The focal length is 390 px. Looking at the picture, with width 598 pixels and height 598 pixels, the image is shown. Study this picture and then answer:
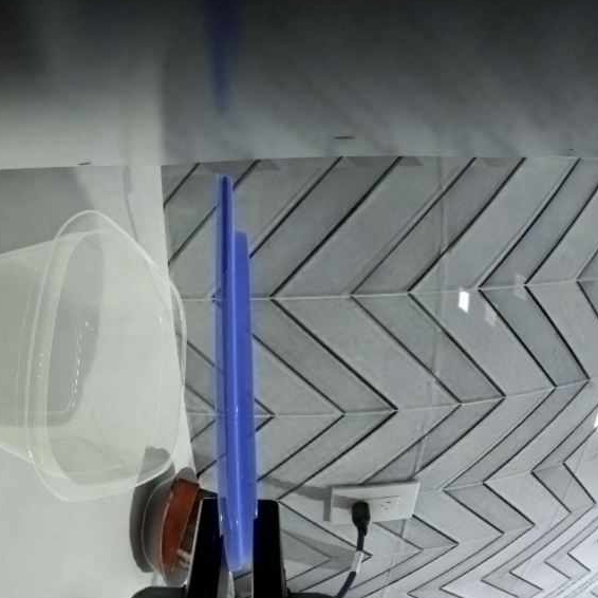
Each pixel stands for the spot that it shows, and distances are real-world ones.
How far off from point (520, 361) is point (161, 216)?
461 mm

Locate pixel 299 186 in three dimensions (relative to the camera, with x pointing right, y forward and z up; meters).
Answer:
(0.001, 0.385, 0.113)

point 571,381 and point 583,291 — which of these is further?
point 571,381

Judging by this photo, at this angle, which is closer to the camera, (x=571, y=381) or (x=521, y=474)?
(x=571, y=381)

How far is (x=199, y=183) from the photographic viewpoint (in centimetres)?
38.3

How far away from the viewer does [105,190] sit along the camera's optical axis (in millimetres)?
260

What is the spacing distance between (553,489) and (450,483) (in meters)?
0.219

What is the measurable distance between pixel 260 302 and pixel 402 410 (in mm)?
218

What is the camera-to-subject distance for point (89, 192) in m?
0.237

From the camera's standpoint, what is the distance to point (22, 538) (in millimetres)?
148

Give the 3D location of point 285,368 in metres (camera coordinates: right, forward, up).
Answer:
(-0.014, 0.443, -0.079)

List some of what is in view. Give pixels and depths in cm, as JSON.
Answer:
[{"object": "clear plastic container", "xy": [32, 359], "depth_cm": 9.8}, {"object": "blue plastic lid", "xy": [241, 387], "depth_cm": 9.0}]

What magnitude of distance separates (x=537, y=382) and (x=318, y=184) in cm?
38.5

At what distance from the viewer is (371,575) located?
567mm

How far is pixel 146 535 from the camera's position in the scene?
29.2cm

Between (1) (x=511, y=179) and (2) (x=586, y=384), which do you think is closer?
(1) (x=511, y=179)

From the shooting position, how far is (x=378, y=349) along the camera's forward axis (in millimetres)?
437

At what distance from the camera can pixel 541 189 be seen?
0.383 meters
